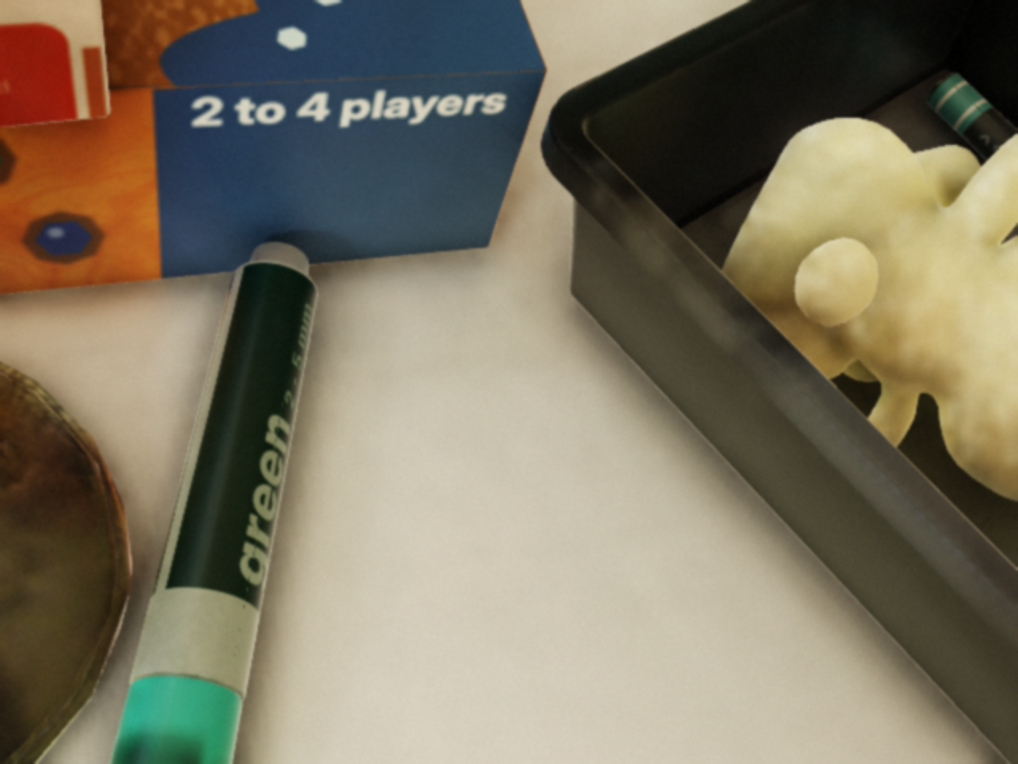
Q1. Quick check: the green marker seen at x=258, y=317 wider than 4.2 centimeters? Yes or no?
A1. No

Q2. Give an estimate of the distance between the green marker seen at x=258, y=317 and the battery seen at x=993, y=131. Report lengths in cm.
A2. 19.2 centimeters

